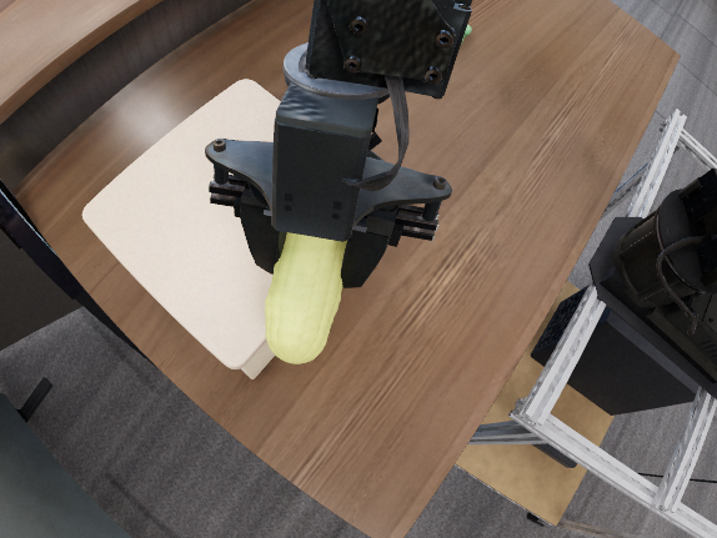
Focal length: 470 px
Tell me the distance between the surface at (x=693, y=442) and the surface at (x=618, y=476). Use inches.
Approx. 3.5 in

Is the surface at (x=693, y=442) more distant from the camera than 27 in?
No

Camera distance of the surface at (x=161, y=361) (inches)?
Approx. 13.8 in

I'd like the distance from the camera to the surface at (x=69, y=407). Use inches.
Approx. 38.2 in

